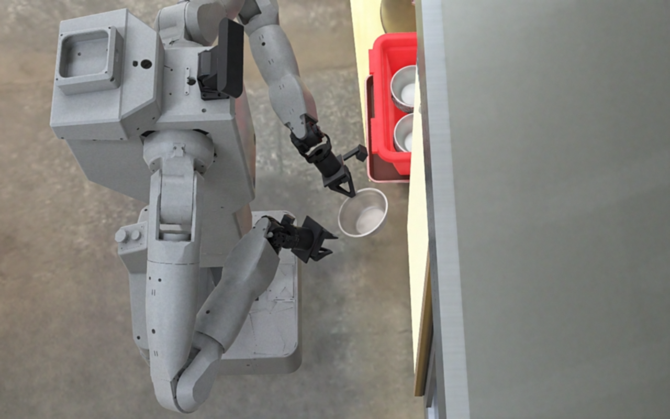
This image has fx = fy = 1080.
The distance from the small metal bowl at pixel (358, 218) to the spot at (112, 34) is 0.9 m.
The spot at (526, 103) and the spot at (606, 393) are 0.6 m apart.
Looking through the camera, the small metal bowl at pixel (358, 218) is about 2.9 m away.
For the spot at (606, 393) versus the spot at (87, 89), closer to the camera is the spot at (606, 393).
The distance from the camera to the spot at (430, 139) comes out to 2.0 m.
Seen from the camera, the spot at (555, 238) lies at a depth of 1.9 m.
